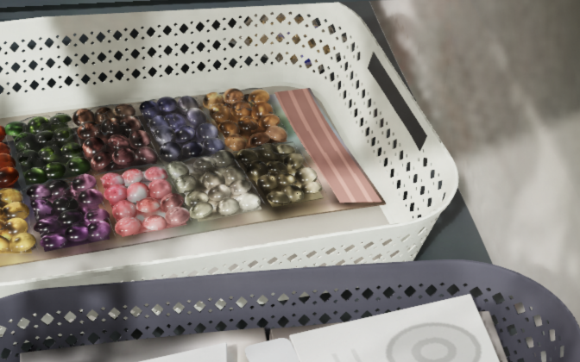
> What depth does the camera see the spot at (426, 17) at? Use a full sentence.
The z-distance from the camera to the spot at (426, 17) is 1081 mm.
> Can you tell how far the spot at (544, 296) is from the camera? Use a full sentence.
From the viewpoint of this photo, the spot at (544, 296) is 823 mm away.
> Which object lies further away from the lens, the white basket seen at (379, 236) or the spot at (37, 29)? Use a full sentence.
In terms of distance to the camera, between the white basket seen at (379, 236) and the spot at (37, 29) the larger belongs to the spot at (37, 29).
